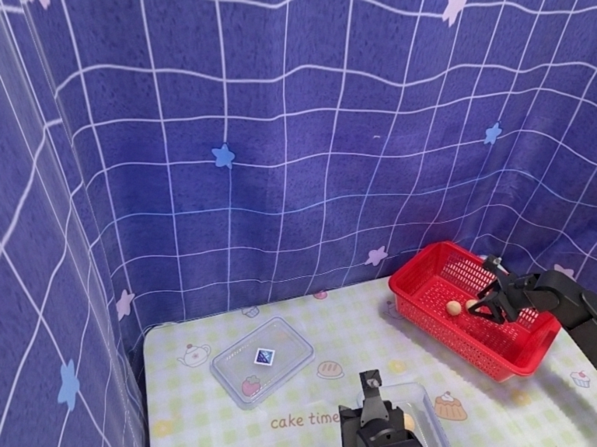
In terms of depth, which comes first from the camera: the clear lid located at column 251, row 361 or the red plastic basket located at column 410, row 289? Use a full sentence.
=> The nearer to the camera, of the clear lid located at column 251, row 361 and the red plastic basket located at column 410, row 289, is the clear lid.
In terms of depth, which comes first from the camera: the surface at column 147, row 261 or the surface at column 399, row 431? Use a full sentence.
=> The nearer to the camera, of the surface at column 147, row 261 and the surface at column 399, row 431, is the surface at column 399, row 431.
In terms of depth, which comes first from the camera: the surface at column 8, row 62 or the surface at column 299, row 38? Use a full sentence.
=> The nearer to the camera, of the surface at column 8, row 62 and the surface at column 299, row 38, is the surface at column 8, row 62.
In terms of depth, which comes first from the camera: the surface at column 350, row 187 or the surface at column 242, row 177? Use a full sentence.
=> The nearer to the camera, of the surface at column 350, row 187 and the surface at column 242, row 177, is the surface at column 242, row 177.
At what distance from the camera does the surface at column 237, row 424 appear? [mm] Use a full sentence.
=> The depth at the surface at column 237, row 424 is 807 millimetres.
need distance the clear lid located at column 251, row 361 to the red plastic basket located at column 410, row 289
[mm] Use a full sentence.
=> From the clear lid located at column 251, row 361 to the red plastic basket located at column 410, row 289 it is 451 millimetres.
